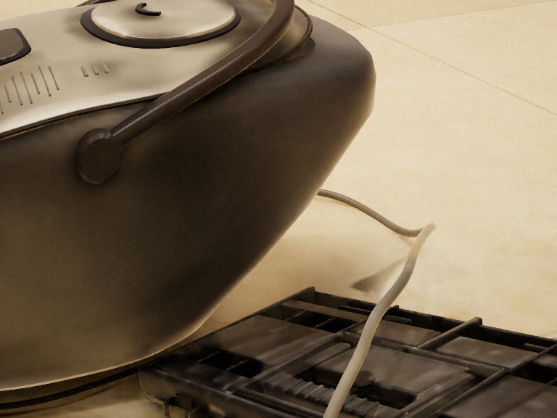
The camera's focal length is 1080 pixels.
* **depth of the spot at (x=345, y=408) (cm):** 59
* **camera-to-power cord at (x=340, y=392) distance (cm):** 53
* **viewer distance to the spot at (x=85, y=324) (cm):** 67
